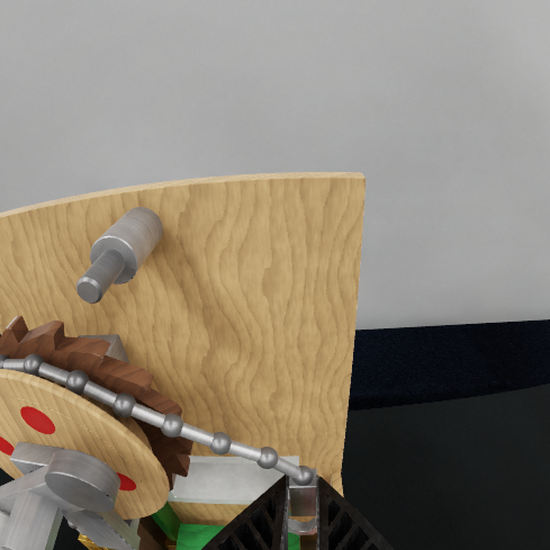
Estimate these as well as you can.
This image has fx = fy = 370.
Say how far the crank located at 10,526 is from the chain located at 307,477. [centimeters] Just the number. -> 10.0
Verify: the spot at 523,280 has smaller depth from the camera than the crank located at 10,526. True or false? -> False
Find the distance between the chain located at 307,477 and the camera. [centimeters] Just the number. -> 10.9
